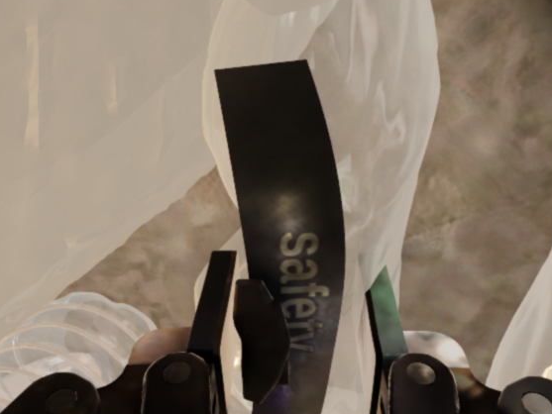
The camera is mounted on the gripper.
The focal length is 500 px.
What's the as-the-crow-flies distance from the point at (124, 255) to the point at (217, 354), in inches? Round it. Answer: 4 inches.
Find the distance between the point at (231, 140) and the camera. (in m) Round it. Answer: 0.08 meters.
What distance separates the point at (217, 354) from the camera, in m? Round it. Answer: 0.10 meters.
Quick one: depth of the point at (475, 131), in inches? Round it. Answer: 5 inches.
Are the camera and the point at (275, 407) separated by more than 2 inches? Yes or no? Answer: Yes.
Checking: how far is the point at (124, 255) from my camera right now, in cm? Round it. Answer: 18 centimeters.
